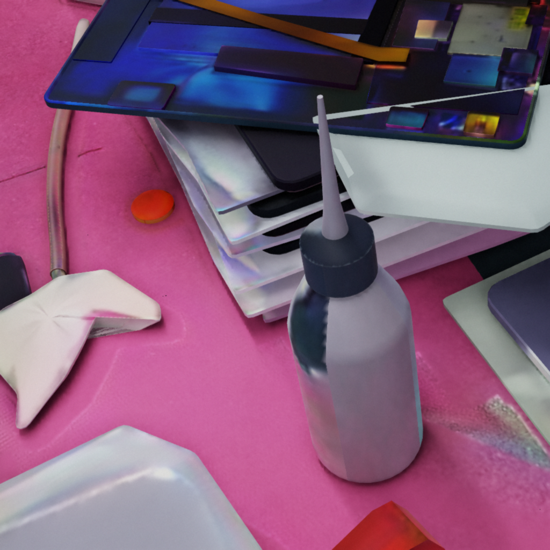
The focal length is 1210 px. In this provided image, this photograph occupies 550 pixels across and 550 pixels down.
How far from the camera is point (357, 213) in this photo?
584 millimetres

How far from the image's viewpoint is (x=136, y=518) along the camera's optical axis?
19.67 inches

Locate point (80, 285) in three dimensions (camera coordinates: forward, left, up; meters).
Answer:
(0.619, 0.099, -0.005)

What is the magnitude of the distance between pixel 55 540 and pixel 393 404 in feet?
0.492

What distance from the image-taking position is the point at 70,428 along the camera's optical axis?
573 millimetres

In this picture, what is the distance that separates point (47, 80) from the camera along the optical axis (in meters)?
0.765

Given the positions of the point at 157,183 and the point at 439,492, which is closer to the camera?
the point at 439,492

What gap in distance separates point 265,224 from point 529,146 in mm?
126

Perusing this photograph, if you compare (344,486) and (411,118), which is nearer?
(344,486)

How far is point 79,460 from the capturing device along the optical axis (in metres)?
0.527

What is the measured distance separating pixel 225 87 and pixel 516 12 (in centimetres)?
15.1

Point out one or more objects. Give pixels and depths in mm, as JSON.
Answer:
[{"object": "squeeze bottle", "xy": [346, 339], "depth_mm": 460}, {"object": "white crumpled cloth", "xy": [30, 351], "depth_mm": 594}]

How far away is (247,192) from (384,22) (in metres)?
0.123

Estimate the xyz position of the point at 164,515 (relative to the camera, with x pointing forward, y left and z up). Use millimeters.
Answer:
(498, 46, -99)

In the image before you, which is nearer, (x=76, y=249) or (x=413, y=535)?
(x=413, y=535)

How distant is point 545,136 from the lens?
548 mm

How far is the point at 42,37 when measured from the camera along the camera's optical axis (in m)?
0.799

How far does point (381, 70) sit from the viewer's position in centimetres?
59.3
